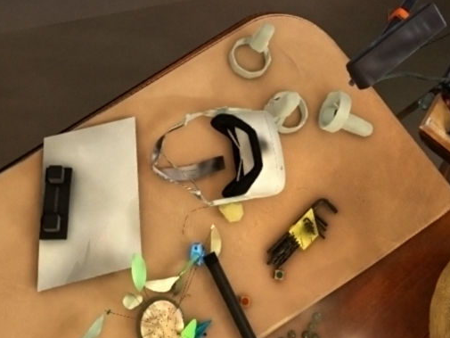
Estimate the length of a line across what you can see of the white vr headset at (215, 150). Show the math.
Physical span ≈ 19.4 cm
Edges: (208, 109), (224, 203)
Apparent span = √((224 - 208)² + (203 - 109)²) = 95 px
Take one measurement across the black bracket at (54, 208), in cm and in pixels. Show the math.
Physical span ≈ 13.7 cm
Edges: (52, 240), (59, 165)
Apparent span = √((59 - 52)² + (240 - 165)²) = 75 px
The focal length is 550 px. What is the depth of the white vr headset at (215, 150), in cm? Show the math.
Depth = focal length × physical span / apparent span = 550 × 19.4 / 95 = 112.3 cm
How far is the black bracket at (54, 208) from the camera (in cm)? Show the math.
Depth = focal length × physical span / apparent span = 550 × 13.7 / 75 = 100.5 cm
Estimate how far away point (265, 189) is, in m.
1.093
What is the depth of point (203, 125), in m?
1.197
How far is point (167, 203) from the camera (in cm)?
112.4
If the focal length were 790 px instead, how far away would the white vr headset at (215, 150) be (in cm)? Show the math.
Depth = focal length × physical span / apparent span = 790 × 19.4 / 95 = 161.3 cm
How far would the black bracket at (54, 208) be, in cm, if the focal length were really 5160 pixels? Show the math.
Depth = focal length × physical span / apparent span = 5160 × 13.7 / 75 = 942.6 cm
